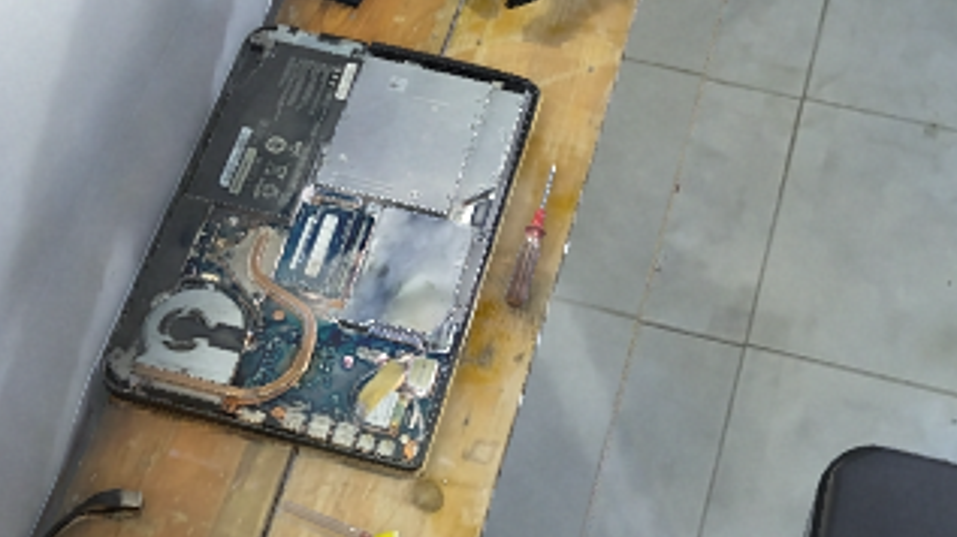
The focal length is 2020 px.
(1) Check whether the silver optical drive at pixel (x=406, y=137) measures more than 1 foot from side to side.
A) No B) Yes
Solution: A
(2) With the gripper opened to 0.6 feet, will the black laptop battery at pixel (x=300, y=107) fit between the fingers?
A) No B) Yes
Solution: B
